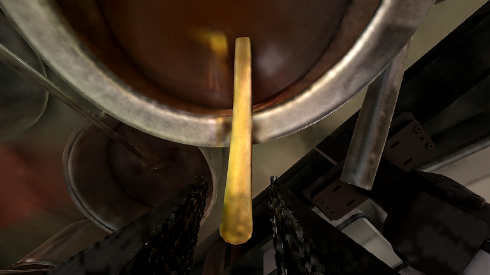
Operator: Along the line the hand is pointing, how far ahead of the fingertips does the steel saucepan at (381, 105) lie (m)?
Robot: roughly 0.072 metres
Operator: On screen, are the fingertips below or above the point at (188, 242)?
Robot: above
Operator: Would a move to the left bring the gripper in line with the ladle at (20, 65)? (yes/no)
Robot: yes
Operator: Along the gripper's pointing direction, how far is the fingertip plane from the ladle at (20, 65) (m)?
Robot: roughly 0.069 metres
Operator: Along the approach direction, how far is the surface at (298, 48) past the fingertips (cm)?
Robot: roughly 9.4 centimetres
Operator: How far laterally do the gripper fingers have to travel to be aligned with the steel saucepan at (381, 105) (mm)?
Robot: right by 134 millimetres
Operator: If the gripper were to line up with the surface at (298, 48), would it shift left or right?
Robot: right
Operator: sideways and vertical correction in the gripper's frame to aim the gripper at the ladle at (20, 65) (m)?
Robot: left by 0.182 metres, then up by 0.064 metres
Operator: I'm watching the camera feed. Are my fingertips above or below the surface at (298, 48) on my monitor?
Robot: below
